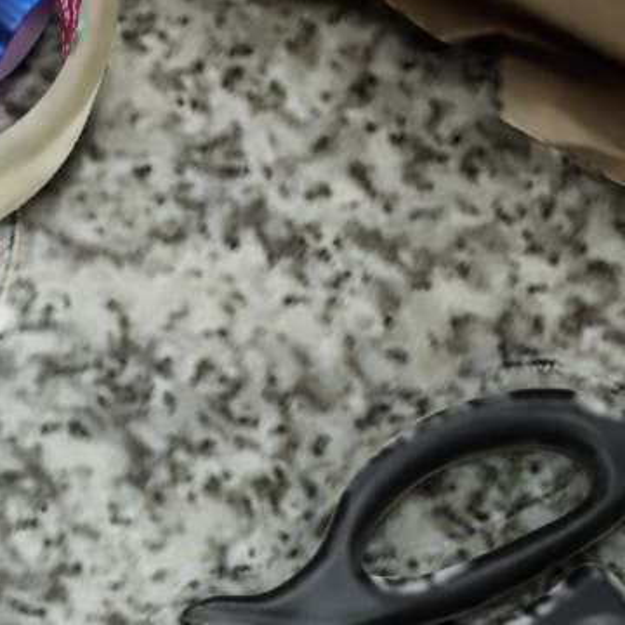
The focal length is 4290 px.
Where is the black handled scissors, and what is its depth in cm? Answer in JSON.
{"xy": [313, 589], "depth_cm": 77.5}
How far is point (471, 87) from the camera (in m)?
0.830
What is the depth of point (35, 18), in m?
0.807
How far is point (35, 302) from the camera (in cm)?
80.1
